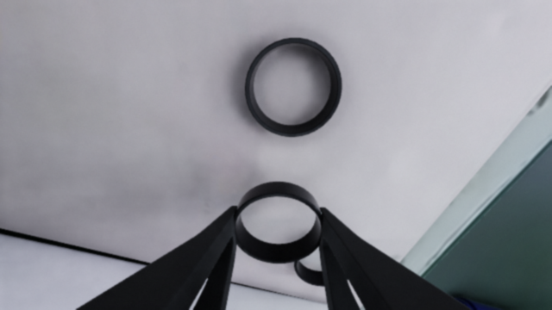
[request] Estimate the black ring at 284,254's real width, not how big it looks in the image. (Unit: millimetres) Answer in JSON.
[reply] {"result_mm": 41}
